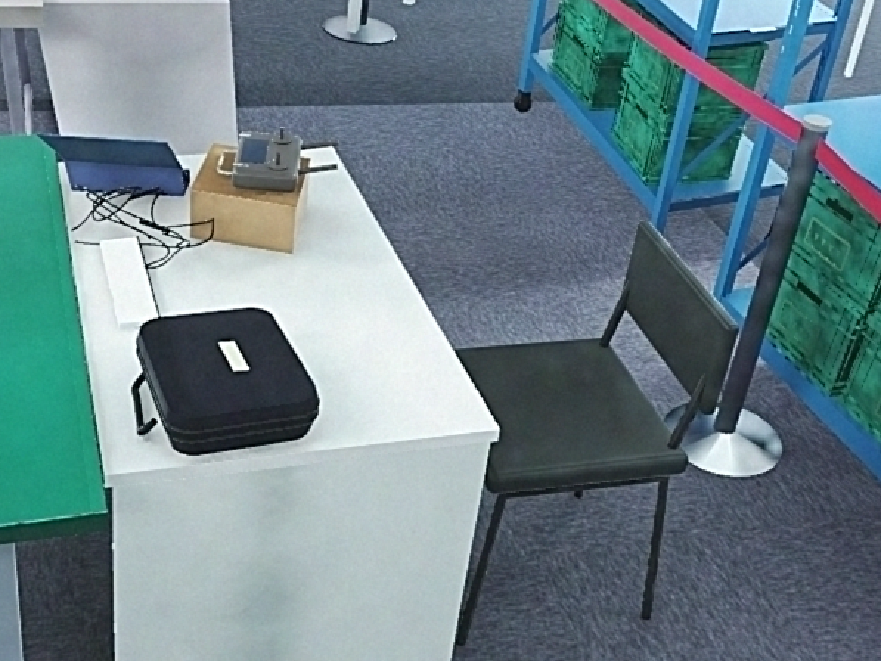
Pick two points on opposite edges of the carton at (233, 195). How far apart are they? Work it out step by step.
Actual size: about 23.2 cm
Edge pixels: (192, 184), (303, 216)
Size in pixels = sqrt((303 - 192)^2 + (216 - 184)^2) = 116 px
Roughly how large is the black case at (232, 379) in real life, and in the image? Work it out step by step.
Actual size: about 29.0 cm
Edge pixels: (131, 391), (308, 371)
Size in pixels = sqrt((308 - 131)^2 + (391 - 371)^2) = 178 px
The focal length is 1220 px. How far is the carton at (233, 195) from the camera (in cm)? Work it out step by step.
Distance = focal length * actual size / size in pixels = 1220 * 23.2 / 116 = 244.0 cm
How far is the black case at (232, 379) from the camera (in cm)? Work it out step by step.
Distance = focal length * actual size / size in pixels = 1220 * 29.0 / 178 = 198.8 cm
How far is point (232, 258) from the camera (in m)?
2.33
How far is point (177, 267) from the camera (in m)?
2.28
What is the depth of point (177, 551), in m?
1.90
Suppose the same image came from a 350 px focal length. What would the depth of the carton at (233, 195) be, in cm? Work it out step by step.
Distance = focal length * actual size / size in pixels = 350 * 23.2 / 116 = 70.0 cm
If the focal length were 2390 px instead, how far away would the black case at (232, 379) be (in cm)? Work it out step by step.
Distance = focal length * actual size / size in pixels = 2390 * 29.0 / 178 = 389.4 cm
